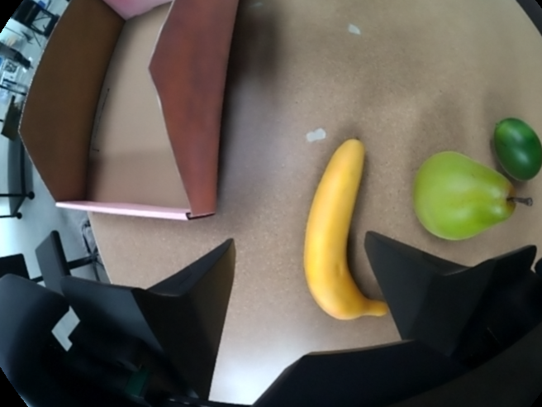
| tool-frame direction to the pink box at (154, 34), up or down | up |
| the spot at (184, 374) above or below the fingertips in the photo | below |
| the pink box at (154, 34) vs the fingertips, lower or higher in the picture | higher |
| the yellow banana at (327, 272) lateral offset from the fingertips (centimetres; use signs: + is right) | 2.3 |
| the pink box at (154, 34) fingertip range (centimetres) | 32.0 |
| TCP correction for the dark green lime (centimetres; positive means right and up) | [21.7, 7.0] |
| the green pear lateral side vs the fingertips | right |
